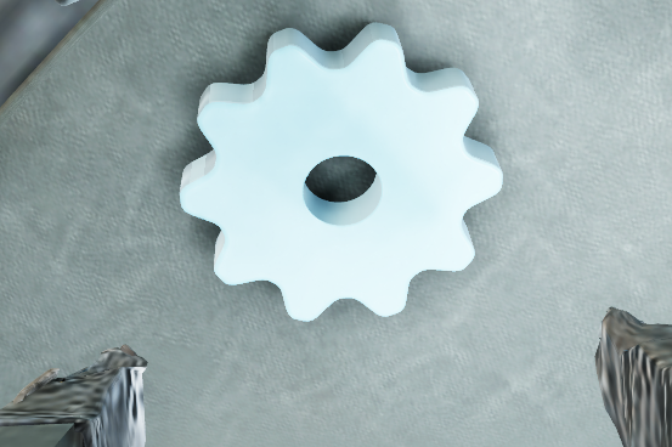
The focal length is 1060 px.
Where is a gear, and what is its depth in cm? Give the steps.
Location: (270, 194)
Opposite edges: (182, 179), (497, 163)
Apparent size = √((497 - 182)² + (179 - 163)²) = 315 px
True size ≈ 5.2 cm
Depth = focal length × true size / apparent size = 1060 × 5.2 / 315 = 17.5 cm
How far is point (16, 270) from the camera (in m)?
0.192
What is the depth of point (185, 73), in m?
0.174
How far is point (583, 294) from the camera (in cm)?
19.7
